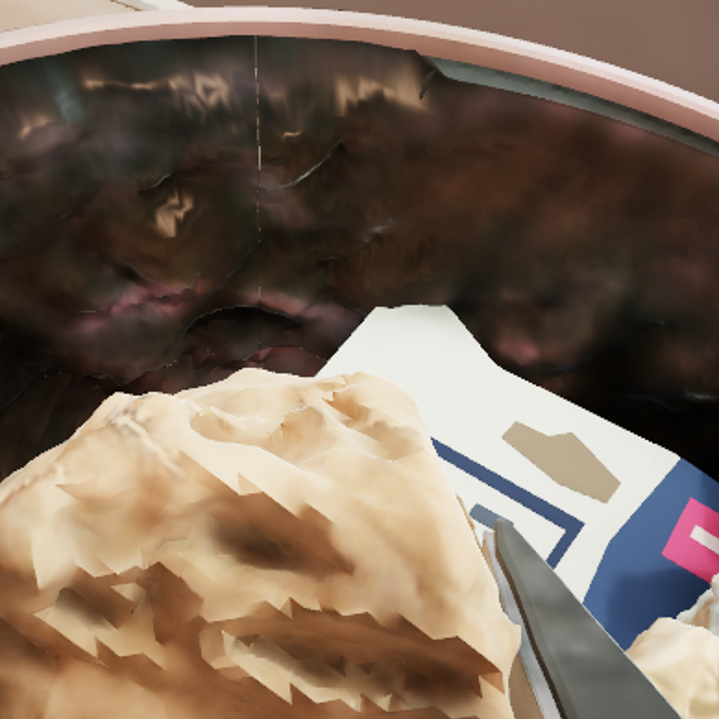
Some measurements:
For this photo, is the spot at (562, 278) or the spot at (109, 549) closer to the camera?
spot at (109, 549)

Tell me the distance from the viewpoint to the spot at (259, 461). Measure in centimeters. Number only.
8

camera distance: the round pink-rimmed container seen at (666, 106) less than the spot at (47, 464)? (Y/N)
N

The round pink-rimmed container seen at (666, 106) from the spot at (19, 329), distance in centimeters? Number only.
11

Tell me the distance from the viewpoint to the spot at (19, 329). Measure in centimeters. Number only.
20

